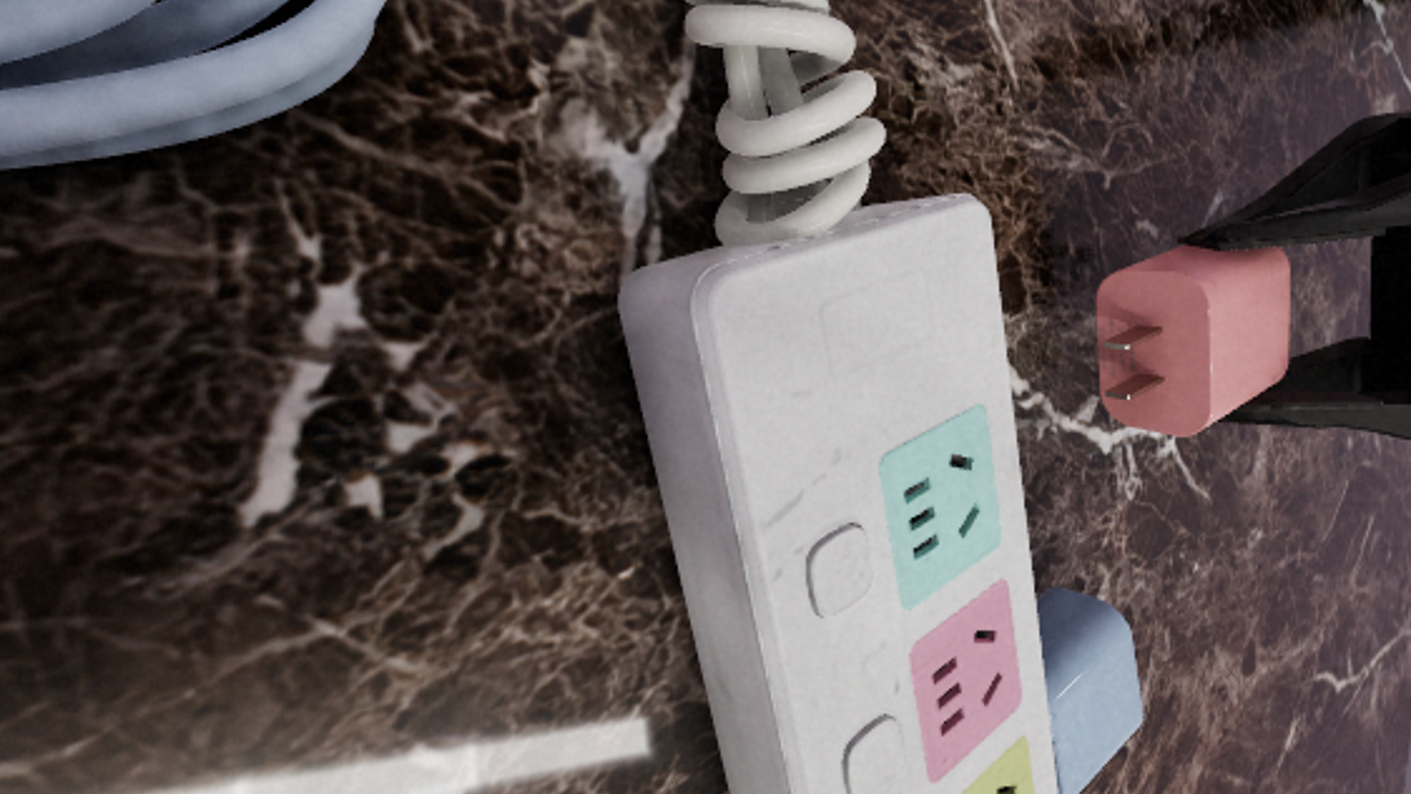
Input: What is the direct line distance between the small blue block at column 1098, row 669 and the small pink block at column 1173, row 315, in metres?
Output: about 0.096 metres
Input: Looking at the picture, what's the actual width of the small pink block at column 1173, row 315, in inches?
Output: about 1.9 inches
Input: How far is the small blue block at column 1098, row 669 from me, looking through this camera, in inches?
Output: about 7.9 inches
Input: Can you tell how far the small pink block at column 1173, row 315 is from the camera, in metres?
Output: about 0.182 metres
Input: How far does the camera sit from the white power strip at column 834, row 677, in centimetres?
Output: about 14.2 centimetres
